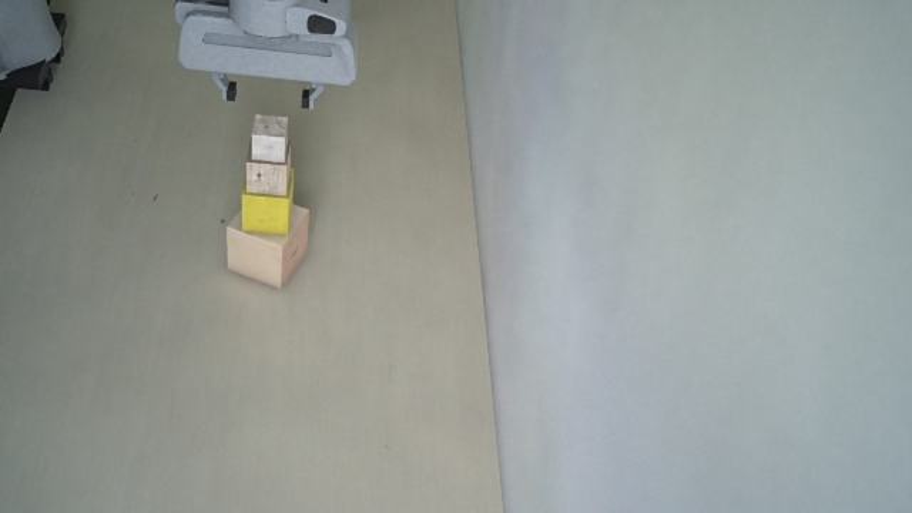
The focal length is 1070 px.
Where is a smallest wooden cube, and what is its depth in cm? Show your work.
Location: (268, 143)
Endpoints: (270, 115), (270, 161)
Span in the image = 161 - 115 = 46 px
Actual span: about 5.5 cm
Distance = focal length * actual span / span in the image = 1070 * 5.5 / 46 = 127.9 cm
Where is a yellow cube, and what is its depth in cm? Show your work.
Location: (261, 218)
Endpoints: (242, 201), (292, 201)
Span in the image = 292 - 242 = 50 px
Actual span: about 6.3 cm
Distance = focal length * actual span / span in the image = 1070 * 6.3 / 50 = 134.8 cm
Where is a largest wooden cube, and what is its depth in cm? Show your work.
Location: (285, 252)
Endpoints: (226, 246), (307, 246)
Span in the image = 307 - 226 = 81 px
Actual span: about 11.2 cm
Distance = focal length * actual span / span in the image = 1070 * 11.2 / 81 = 148.0 cm
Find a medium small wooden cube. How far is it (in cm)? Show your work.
Location: (271, 180)
Endpoints: (246, 164), (290, 168)
Span in the image = sqrt((290 - 246)^2 + (168 - 164)^2) = 44 px
Actual span: about 5.3 cm
Distance = focal length * actual span / span in the image = 1070 * 5.3 / 44 = 128.9 cm
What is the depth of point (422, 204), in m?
1.579
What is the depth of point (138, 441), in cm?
123.4
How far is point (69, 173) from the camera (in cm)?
152.7
